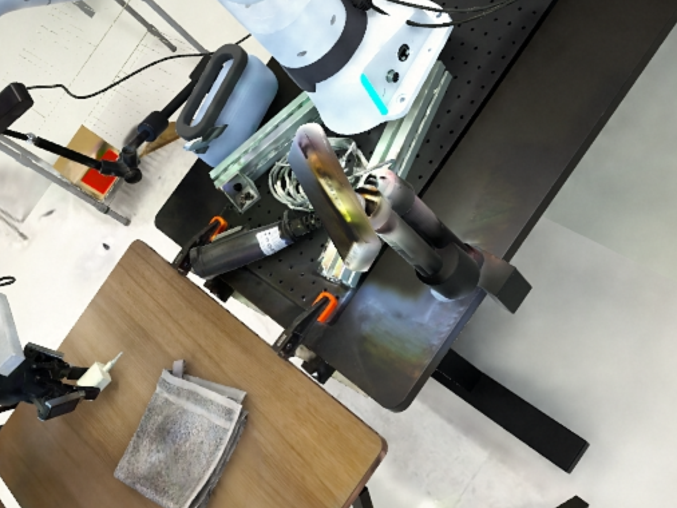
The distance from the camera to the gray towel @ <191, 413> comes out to 1.15 meters.
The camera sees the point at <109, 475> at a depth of 1.22 meters.
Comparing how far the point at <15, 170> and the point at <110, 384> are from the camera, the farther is the point at <15, 170>.
